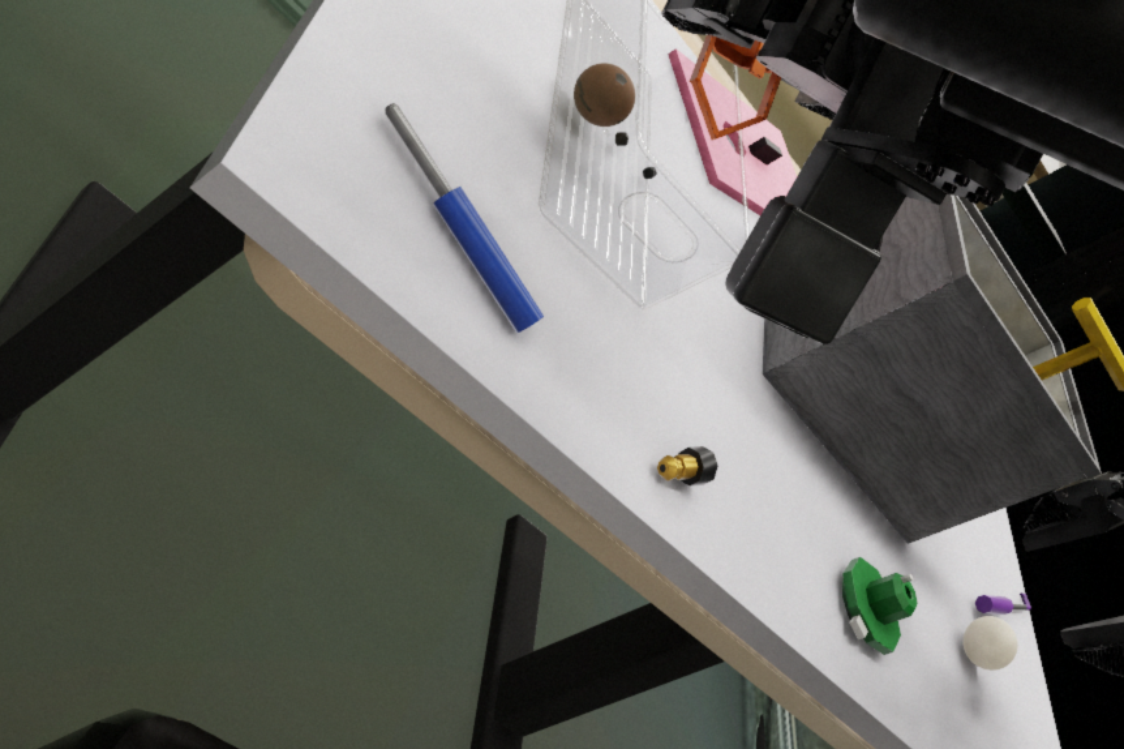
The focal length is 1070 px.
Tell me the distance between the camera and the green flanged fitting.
26.6 inches
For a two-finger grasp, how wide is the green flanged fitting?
1.7 inches
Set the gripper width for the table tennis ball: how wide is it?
1.5 inches
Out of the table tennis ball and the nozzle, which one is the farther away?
The table tennis ball
